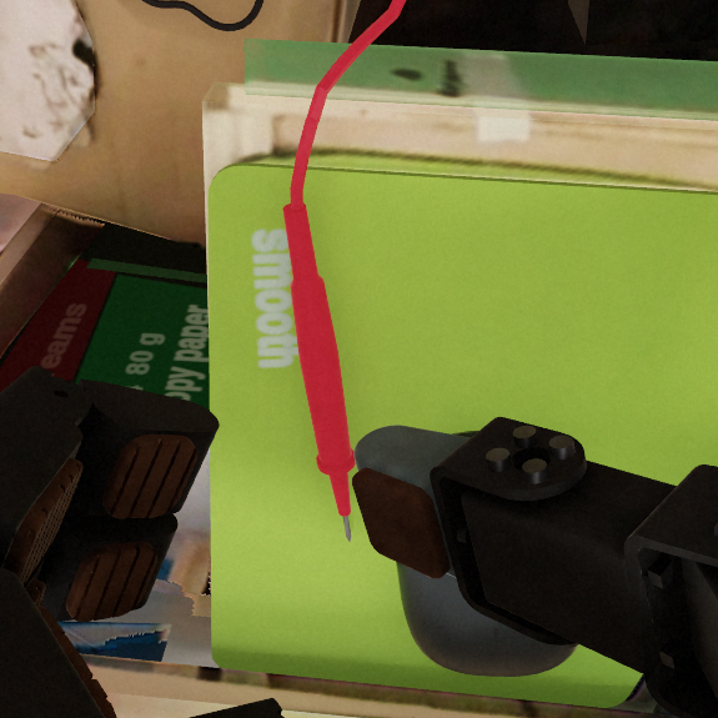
What's the camera's distance to the red test probe near column 321, row 376?
Answer:
25 centimetres
What is the distance between the red test probe near column 321, row 376 and the spot at column 355, row 232, measured point to point?
Answer:
4 centimetres
Please verify whether the lens is less than 9 centimetres from the spot at column 56, row 555. True or false?
Answer:
false
